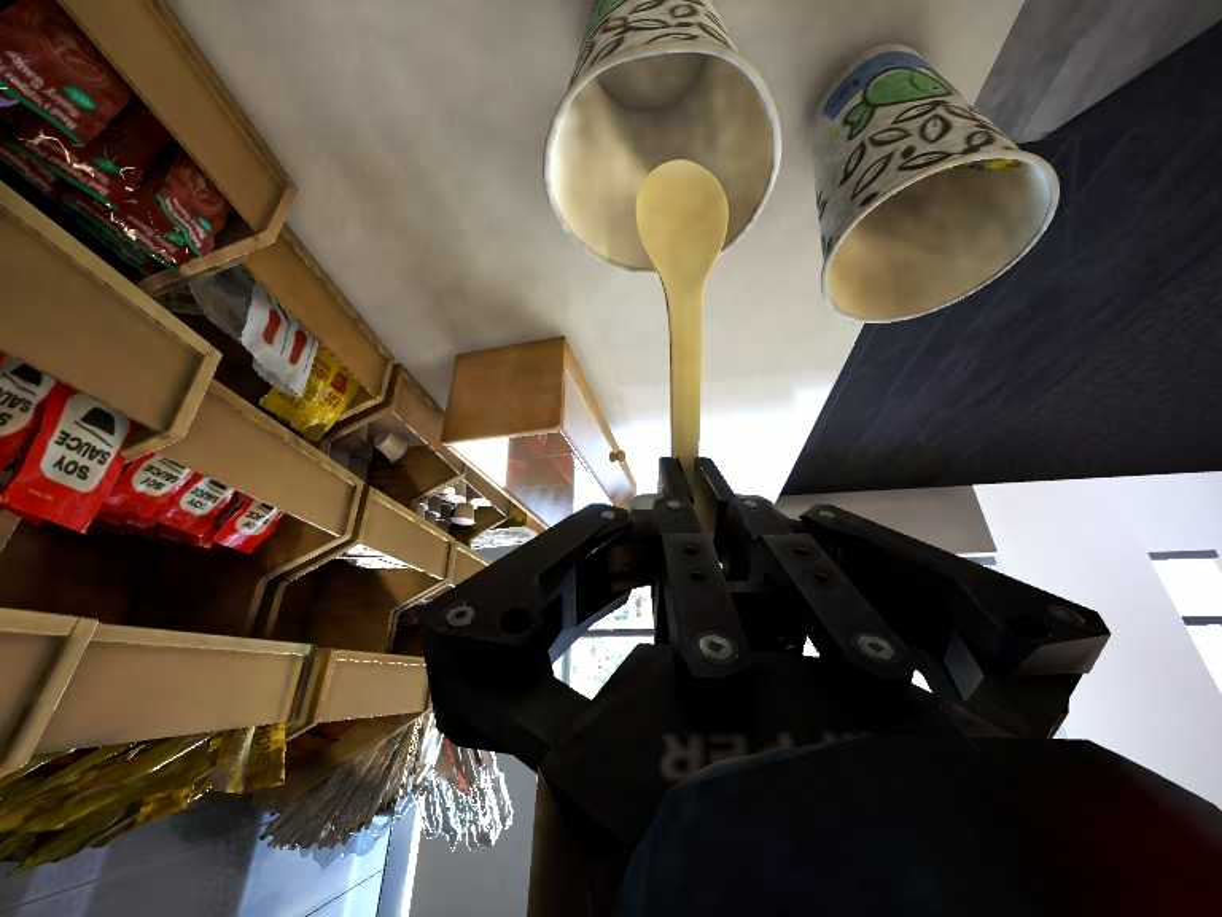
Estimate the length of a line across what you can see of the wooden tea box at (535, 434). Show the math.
Real span ≈ 15.0 cm
Edges: (471, 467), (598, 402)
Span in the image = √((598 − 471)² + (467 − 402)²) = 143 px
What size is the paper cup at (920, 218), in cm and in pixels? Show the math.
Real span ≈ 12.4 cm
Edges: (808, 125), (992, 279)
Span in the image = √((992 − 808)² + (279 − 125)²) = 240 px
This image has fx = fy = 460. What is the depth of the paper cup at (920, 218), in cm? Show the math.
Distance = focal length × real span ÷ span in the image = 460 × 12.4 ÷ 240 = 23.8 cm
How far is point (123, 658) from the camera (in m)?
0.213
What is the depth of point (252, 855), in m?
0.451
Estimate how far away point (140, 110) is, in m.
0.222
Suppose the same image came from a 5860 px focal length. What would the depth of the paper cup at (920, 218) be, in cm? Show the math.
Distance = focal length × real span ÷ span in the image = 5860 × 12.4 ÷ 240 = 302.8 cm
